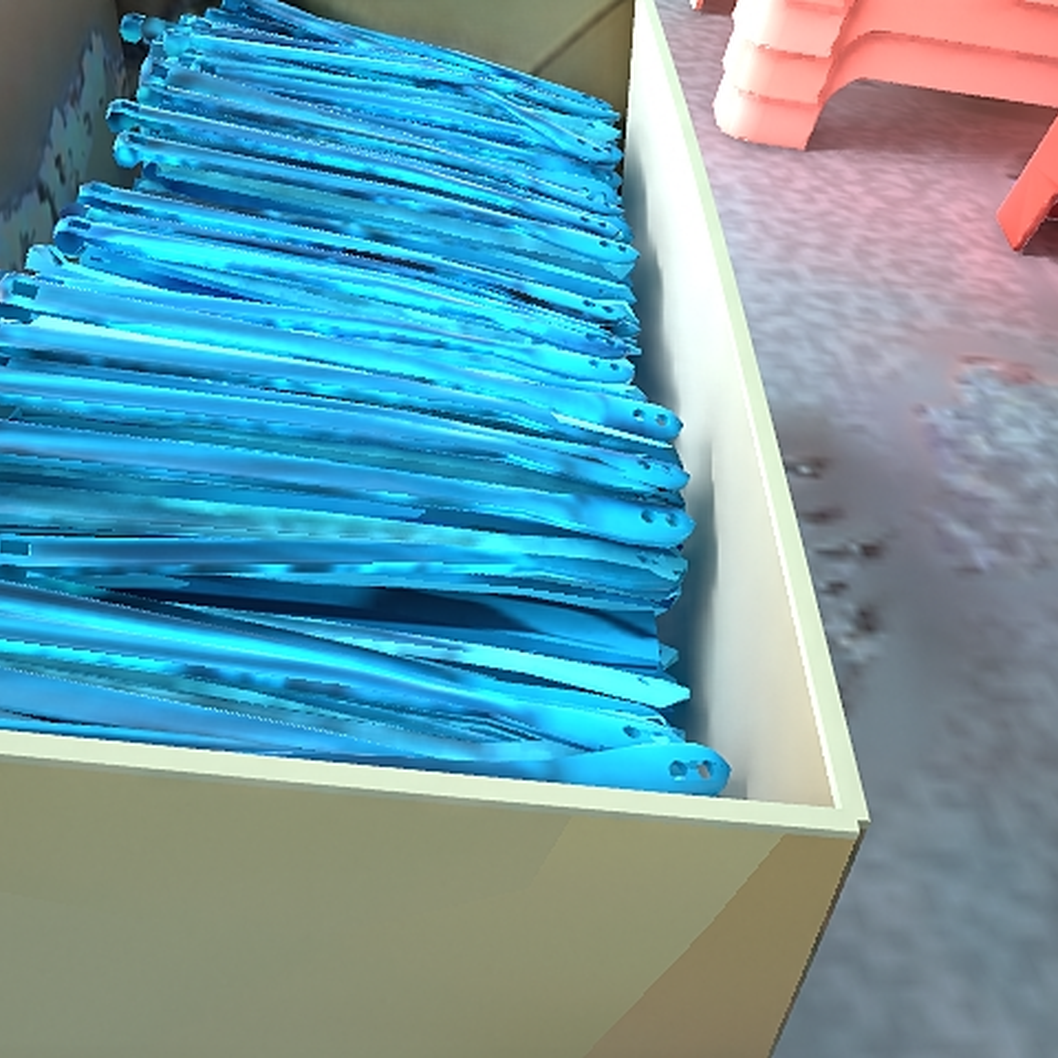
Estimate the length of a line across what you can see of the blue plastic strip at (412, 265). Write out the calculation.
True size ≈ 14.1 cm
Endpoints: (79, 189), (625, 315)
Size in pixels = sqrt((625 - 79)^2 + (315 - 189)^2) = 560 px
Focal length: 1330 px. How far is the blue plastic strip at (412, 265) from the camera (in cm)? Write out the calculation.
Depth = focal length * true size / size in pixels = 1330 * 14.1 / 560 = 33.5 cm
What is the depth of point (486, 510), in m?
0.245
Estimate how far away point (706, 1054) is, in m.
0.196
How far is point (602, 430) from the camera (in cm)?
26.7
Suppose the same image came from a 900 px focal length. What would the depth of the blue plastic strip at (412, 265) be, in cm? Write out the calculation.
Depth = focal length * true size / size in pixels = 900 * 14.1 / 560 = 22.7 cm
